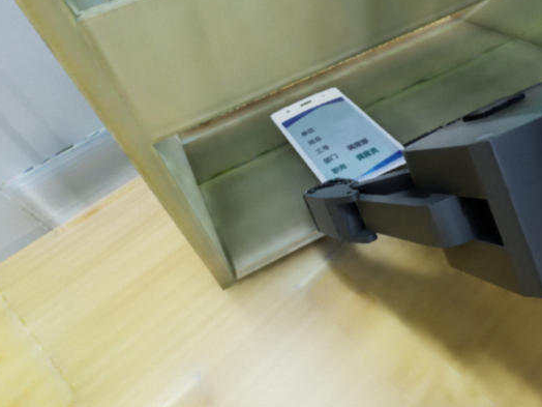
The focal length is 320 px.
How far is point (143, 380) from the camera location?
217 millimetres

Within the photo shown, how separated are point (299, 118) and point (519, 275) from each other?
0.225 metres

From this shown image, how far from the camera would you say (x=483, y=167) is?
3.85 inches

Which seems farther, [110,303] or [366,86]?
[366,86]

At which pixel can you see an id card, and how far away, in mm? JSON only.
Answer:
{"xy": [328, 121], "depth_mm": 288}

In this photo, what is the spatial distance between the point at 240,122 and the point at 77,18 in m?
0.250

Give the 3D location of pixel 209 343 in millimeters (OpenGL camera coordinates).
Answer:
(-44, -96, -225)

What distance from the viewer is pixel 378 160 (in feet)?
0.836

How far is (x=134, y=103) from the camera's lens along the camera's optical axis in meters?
0.121

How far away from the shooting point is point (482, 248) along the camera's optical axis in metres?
0.114

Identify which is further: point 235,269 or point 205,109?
point 235,269

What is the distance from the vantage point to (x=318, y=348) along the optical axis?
21.1cm

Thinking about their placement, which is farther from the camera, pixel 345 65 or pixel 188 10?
pixel 345 65

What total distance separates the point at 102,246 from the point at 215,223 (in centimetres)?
12.1

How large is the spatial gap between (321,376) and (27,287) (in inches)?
10.54

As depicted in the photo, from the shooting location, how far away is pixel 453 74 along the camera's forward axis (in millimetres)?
326

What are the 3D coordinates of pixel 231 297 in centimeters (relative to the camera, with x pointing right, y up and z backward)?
(-3.1, -6.9, -24.3)

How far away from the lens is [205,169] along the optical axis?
1.009 feet
